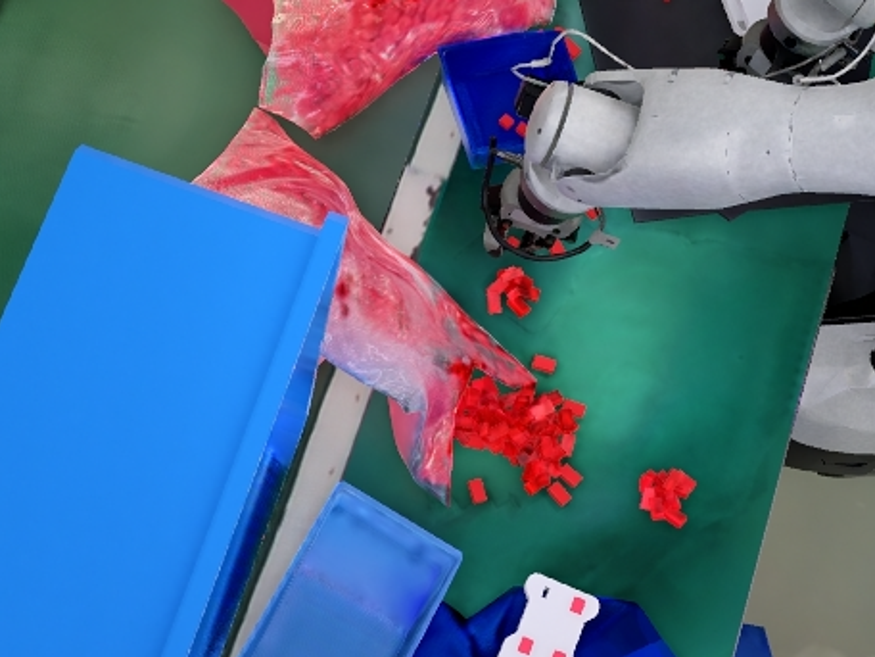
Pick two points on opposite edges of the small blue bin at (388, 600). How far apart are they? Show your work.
Real span ≈ 13.0 cm
Edge pixels: (284, 574), (414, 649)
Apparent span = √((414 − 284)² + (649 − 574)²) = 150 px
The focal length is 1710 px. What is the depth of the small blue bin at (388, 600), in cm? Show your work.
Distance from the camera = focal length × real span / apparent span = 1710 × 13.0 / 150 = 148.2 cm
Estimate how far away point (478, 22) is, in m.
1.683
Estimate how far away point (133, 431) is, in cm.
108.1
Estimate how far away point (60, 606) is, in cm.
104.1
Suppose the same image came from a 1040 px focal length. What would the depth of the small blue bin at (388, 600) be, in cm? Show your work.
Distance from the camera = focal length × real span / apparent span = 1040 × 13.0 / 150 = 90.1 cm
